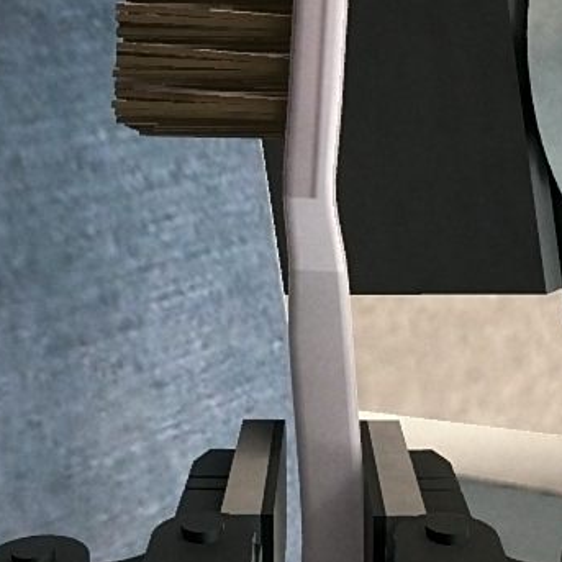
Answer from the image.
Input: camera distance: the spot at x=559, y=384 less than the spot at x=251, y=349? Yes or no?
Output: No
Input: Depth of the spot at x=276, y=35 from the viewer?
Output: ~13.1 centimeters
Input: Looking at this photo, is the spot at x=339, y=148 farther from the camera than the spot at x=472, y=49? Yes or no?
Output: Yes
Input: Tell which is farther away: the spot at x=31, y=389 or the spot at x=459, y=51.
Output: The spot at x=459, y=51
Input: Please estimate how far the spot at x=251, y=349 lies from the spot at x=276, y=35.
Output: ~12.6 centimeters
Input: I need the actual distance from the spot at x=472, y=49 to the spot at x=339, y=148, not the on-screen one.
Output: ~7.5 centimeters
